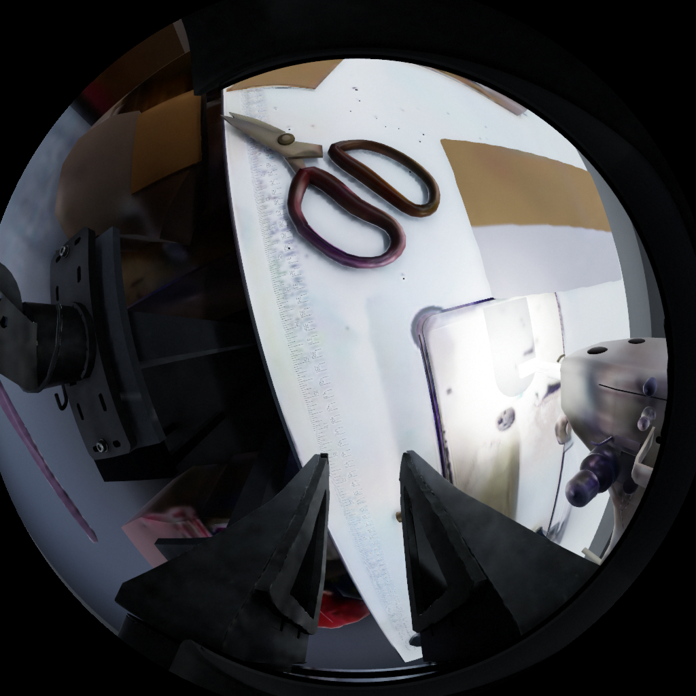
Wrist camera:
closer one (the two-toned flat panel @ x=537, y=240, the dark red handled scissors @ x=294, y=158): dark red handled scissors
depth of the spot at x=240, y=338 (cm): 59.8
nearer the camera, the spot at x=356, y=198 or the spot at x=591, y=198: spot at x=356, y=198
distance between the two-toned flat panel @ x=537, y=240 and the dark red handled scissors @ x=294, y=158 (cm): 24.7
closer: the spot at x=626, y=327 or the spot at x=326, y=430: spot at x=326, y=430
